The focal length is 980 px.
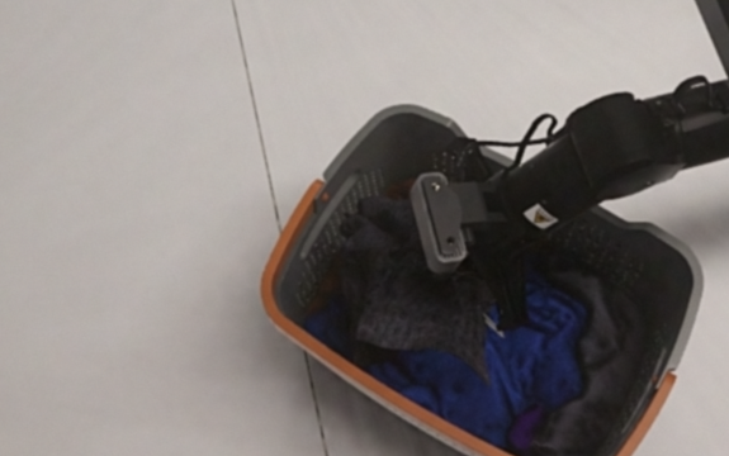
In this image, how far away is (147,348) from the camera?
1.111 metres

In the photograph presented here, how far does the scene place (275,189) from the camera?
116.6cm

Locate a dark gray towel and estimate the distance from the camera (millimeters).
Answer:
(426, 319), 845 millimeters

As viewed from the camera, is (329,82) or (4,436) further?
(329,82)

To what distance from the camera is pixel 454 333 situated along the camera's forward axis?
84.5cm

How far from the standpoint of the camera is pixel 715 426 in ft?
3.391

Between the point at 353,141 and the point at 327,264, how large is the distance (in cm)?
17.5

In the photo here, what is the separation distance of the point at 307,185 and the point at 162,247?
7.02 inches

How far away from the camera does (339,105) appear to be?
1.198 m

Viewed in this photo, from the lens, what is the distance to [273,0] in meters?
1.257

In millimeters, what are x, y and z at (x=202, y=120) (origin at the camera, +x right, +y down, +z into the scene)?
(-195, -130, 1203)

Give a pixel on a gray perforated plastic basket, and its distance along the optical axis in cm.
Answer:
(651, 278), 98.7 cm

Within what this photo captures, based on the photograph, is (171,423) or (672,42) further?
(672,42)

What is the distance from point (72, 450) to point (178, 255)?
9.17 inches

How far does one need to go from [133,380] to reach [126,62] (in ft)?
1.306

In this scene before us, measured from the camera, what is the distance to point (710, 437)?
1030 mm

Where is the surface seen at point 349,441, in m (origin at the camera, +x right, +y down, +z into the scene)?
(-0.015, 0.226, 1.059)

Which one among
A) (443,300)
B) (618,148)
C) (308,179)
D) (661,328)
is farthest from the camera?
(308,179)

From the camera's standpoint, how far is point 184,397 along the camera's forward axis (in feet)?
3.574
